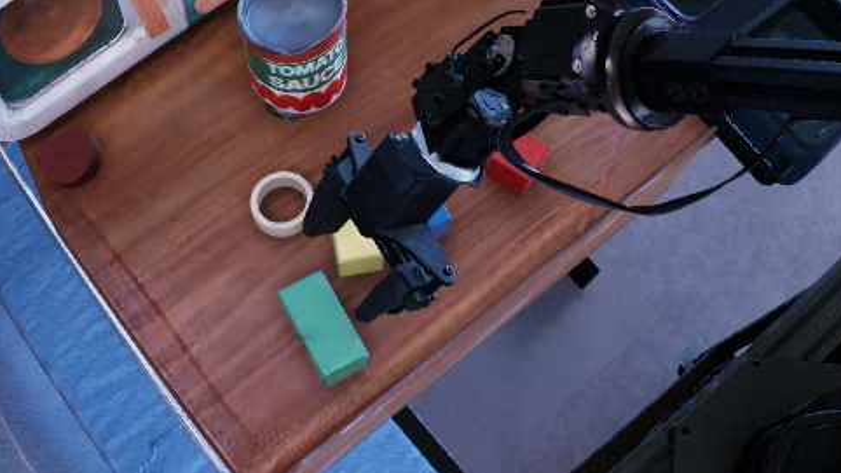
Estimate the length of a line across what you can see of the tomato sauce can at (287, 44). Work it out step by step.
Actual span ~ 6.5 cm
Opposite edges: (246, 54), (345, 31)
Span in the image = sqrt((345 - 246)**2 + (54 - 31)**2) = 102 px
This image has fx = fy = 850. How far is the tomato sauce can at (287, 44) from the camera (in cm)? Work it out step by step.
Distance = focal length * actual span / span in the image = 850 * 6.5 / 102 = 54.2 cm
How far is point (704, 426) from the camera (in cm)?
50.5
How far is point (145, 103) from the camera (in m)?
0.57
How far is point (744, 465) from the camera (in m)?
0.47
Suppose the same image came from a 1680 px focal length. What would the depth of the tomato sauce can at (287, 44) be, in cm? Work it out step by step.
Distance = focal length * actual span / span in the image = 1680 * 6.5 / 102 = 107.1 cm
